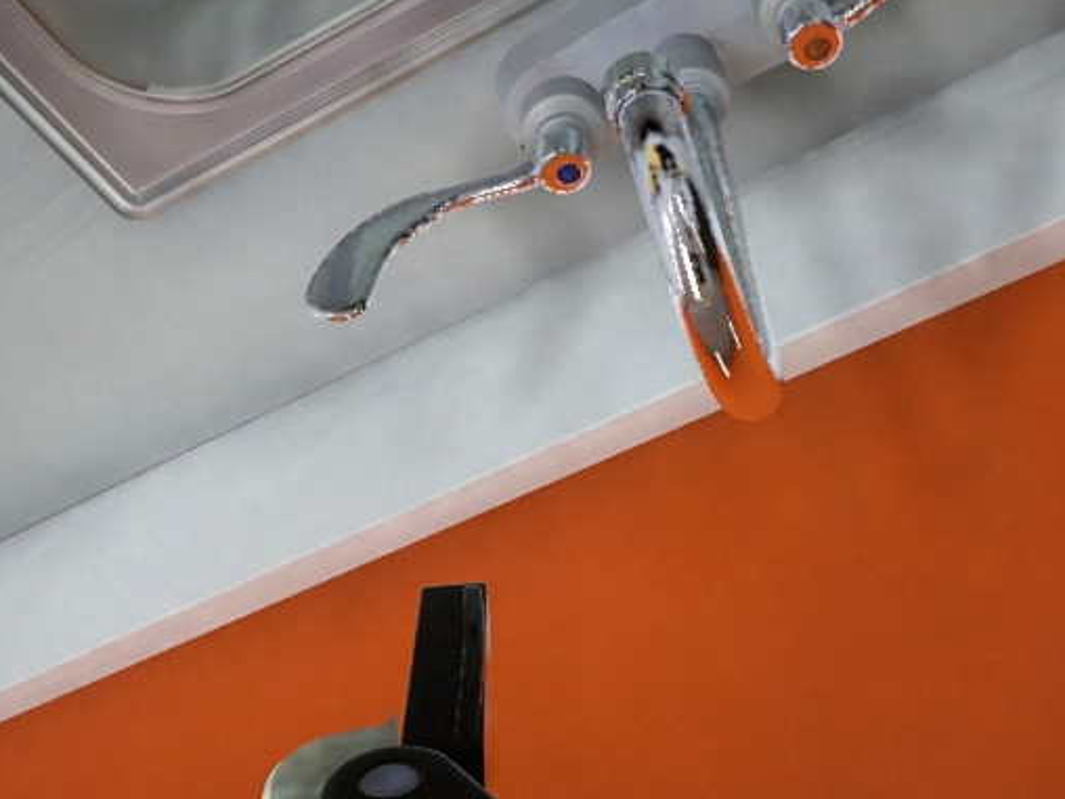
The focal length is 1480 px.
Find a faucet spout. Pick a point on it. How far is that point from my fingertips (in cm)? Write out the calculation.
Where the fingertips would meet: at (781, 608), depth: about 17.4 cm
Faucet spout: at (741, 338), depth: about 38.2 cm
Forward = object depth - fingertip depth = 38.2 - 17.4 = 20.8 cm
Right of the fingertips: about 1.0 cm
Down from the fingertips: about -4.0 cm
Distance = sqrt(forward^2 + right^2 + down^2) = sqrt(20.8^2 + 1.0^2 + (-4.0)^2) = 21.2 cm
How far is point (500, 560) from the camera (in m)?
0.60
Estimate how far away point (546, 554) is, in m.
0.59
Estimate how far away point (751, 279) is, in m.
0.47
